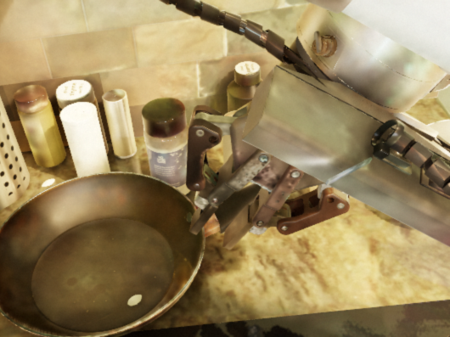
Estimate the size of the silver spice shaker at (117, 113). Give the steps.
Actual span ≈ 8.3 cm
Endpoints: (113, 89), (126, 157)
Apparent span = √((126 − 113)² + (157 − 89)²) = 69 px
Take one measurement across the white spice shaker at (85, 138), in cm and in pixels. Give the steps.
Actual span ≈ 3.7 cm
Endpoints: (67, 143), (101, 135)
Apparent span = √((101 − 67)² + (143 − 135)²) = 35 px
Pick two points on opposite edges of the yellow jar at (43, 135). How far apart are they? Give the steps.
Actual span ≈ 3.8 cm
Endpoints: (28, 140), (59, 130)
Apparent span = √((59 − 28)² + (140 − 130)²) = 33 px
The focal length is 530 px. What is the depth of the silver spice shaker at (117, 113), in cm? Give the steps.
Depth = focal length × actual span / apparent span = 530 × 8.3 / 69 = 63.8 cm
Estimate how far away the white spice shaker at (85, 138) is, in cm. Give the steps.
Depth = focal length × actual span / apparent span = 530 × 3.7 / 35 = 56.0 cm
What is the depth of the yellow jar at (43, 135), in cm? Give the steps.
Depth = focal length × actual span / apparent span = 530 × 3.8 / 33 = 61.0 cm
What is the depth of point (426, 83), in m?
0.29
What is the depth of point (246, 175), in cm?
37.4
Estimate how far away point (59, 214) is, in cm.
55.3
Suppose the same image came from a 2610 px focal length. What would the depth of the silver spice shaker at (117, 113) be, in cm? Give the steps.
Depth = focal length × actual span / apparent span = 2610 × 8.3 / 69 = 314.0 cm
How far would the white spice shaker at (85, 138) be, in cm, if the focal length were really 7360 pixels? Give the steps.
Depth = focal length × actual span / apparent span = 7360 × 3.7 / 35 = 778.1 cm
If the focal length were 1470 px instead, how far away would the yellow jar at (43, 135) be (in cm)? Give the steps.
Depth = focal length × actual span / apparent span = 1470 × 3.8 / 33 = 169.3 cm
